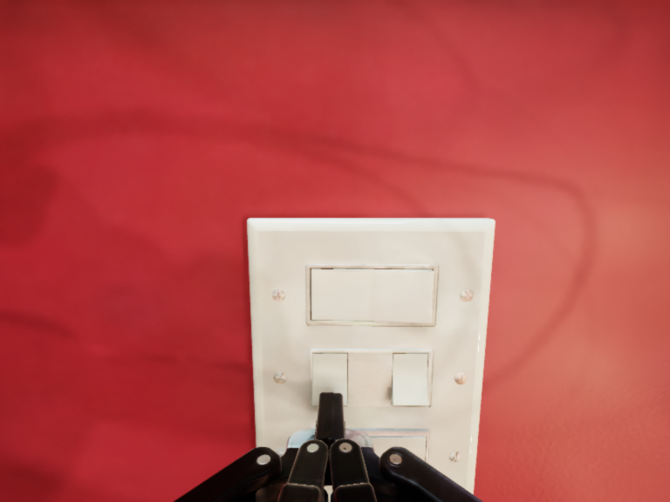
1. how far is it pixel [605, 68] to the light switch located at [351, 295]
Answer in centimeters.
16cm
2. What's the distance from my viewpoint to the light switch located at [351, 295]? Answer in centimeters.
18cm
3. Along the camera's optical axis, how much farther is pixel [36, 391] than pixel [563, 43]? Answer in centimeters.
3cm
